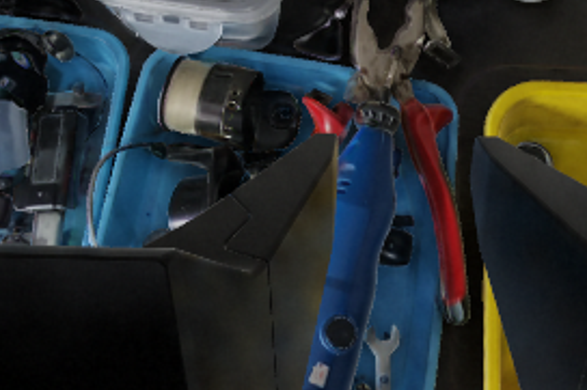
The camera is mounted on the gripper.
How far does point (385, 59) sit from the gripper fingertips? Use a full sentence.
=> Measured at the fingertips, my distance to point (385, 59) is 23.4 centimetres.
